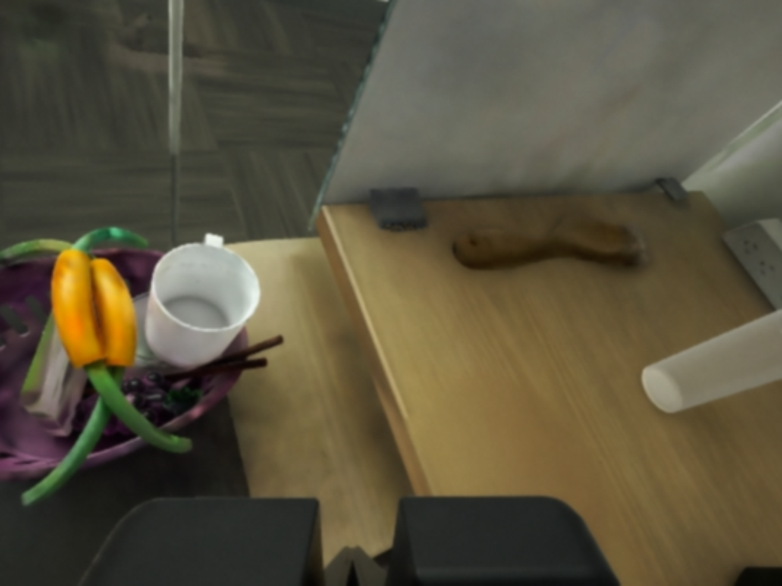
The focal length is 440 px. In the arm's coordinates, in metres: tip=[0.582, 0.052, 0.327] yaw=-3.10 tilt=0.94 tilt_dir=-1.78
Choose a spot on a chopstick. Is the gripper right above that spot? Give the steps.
Chopstick: at (267, 344)
Where the gripper would land: (239, 562)
Gap right in the picture ~ -0.015 m (measured in the arm's xy plane; from this camera angle, the point appears right of the landing spot)
Gap up in the picture ~ 0.148 m
Picture right, in the arm's axes = (cos(yaw), sin(yaw)) = (cos(-3.10), sin(-3.10)) = (-0.999, -0.042)
Picture up, in the arm's axes = (-sin(yaw), cos(yaw)) = (0.042, -0.999)
Move = gap right * picture right + gap up * picture up = -0.015 * (-0.999, -0.042) + 0.148 * (0.042, -0.999) = (0.021, -0.147) m
Target = tip + move = (0.582, 0.052) + (0.021, -0.147) = (0.603, -0.095) m
Distance to move = sqrt(0.021**2 + (-0.147)**2) = 0.148 m
Lined up (within 0.02 m)? 0.148 >= 0.02, so no
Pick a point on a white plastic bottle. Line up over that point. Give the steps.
White plastic bottle: at (753, 366)
Where the gripper would land: (239, 562)
Gap right in the picture ~ 0.372 m
Gap up in the picture ~ 0.136 m
Picture right, in the arm's axes = (cos(yaw), sin(yaw)) = (cos(-3.10), sin(-3.10)) = (-0.999, -0.042)
Picture up, in the arm's axes = (-sin(yaw), cos(yaw)) = (0.042, -0.999)
Move = gap right * picture right + gap up * picture up = 0.372 * (-0.999, -0.042) + 0.136 * (0.042, -0.999) = (-0.366, -0.151) m
Target = tip + move = (0.582, 0.052) + (-0.366, -0.151) = (0.216, -0.099) m
Distance to move = sqrt((-0.366)**2 + (-0.151)**2) = 0.396 m
Lined up to begin with (within 0.02 m)? 0.396 >= 0.02, so no
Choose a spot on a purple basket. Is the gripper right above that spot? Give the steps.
Purple basket: at (94, 344)
Where the gripper would land: (239, 562)
Gap right in the picture ~ -0.117 m
Gap up in the picture ~ 0.107 m
Picture right, in the arm's axes = (cos(yaw), sin(yaw)) = (cos(-3.10), sin(-3.10)) = (-0.999, -0.042)
Picture up, in the arm's axes = (-sin(yaw), cos(yaw)) = (0.042, -0.999)
Move = gap right * picture right + gap up * picture up = -0.117 * (-0.999, -0.042) + 0.107 * (0.042, -0.999) = (0.121, -0.102) m
Target = tip + move = (0.582, 0.052) + (0.121, -0.102) = (0.703, -0.050) m
Distance to move = sqrt(0.121**2 + (-0.102)**2) = 0.158 m
Lined up (within 0.02 m)? 0.158 >= 0.02, so no
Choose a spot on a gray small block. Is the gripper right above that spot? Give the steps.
Gray small block: at (386, 213)
Where the gripper would land: (239, 562)
Gap right in the picture ~ 0.077 m
Gap up in the picture ~ 0.290 m
Picture right, in the arm's axes = (cos(yaw), sin(yaw)) = (cos(-3.10), sin(-3.10)) = (-0.999, -0.042)
Picture up, in the arm's axes = (-sin(yaw), cos(yaw)) = (0.042, -0.999)
Move = gap right * picture right + gap up * picture up = 0.077 * (-0.999, -0.042) + 0.290 * (0.042, -0.999) = (-0.065, -0.293) m
Target = tip + move = (0.582, 0.052) + (-0.065, -0.293) = (0.517, -0.241) m
Distance to move = sqrt((-0.065)**2 + (-0.293)**2) = 0.300 m
Lined up (within 0.02 m)? 0.300 >= 0.02, so no
